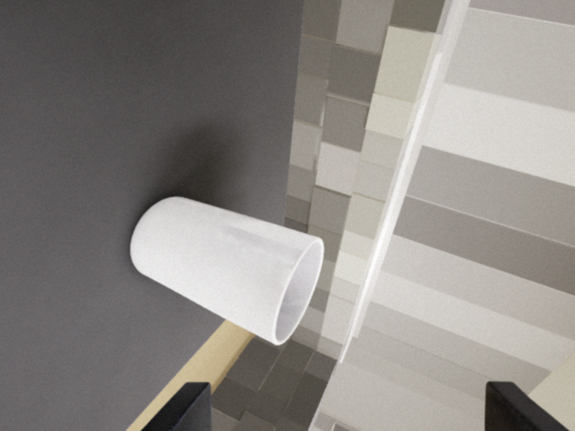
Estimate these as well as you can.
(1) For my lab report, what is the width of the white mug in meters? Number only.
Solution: 0.071
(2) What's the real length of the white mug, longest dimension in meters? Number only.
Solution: 0.144
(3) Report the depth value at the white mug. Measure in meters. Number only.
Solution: 0.196
